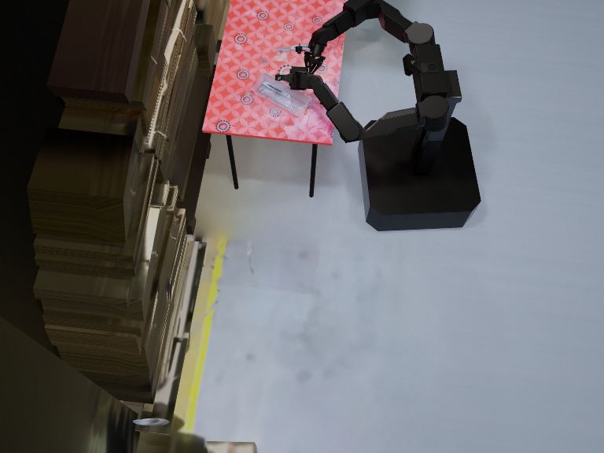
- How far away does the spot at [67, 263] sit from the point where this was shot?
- 2.49 meters
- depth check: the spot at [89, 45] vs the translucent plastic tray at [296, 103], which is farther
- the translucent plastic tray at [296, 103]
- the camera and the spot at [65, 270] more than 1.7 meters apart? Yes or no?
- yes
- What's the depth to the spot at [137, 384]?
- 2.96 meters
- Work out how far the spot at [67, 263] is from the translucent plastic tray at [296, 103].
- 1.28 meters
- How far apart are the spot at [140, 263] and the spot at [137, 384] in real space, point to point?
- 0.69 meters
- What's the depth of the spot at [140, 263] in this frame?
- 2.61 meters
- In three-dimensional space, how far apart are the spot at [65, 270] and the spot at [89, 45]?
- 0.89 meters
